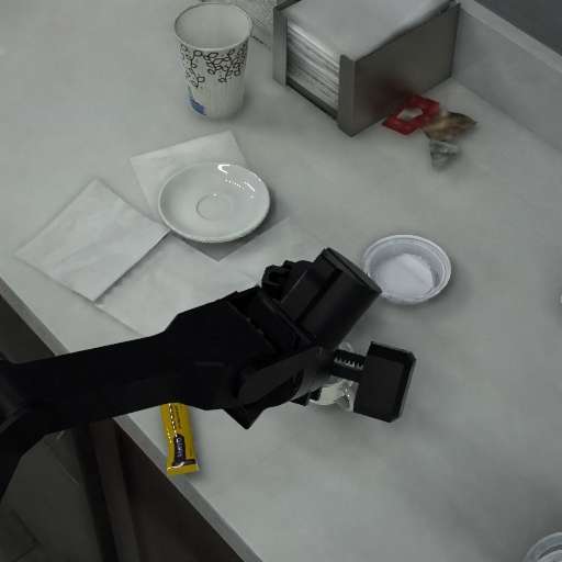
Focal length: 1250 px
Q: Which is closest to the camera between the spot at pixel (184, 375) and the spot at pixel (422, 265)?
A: the spot at pixel (184, 375)
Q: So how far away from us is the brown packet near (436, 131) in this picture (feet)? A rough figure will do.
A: 5 feet
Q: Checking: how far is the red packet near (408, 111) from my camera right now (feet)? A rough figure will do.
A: 5 feet
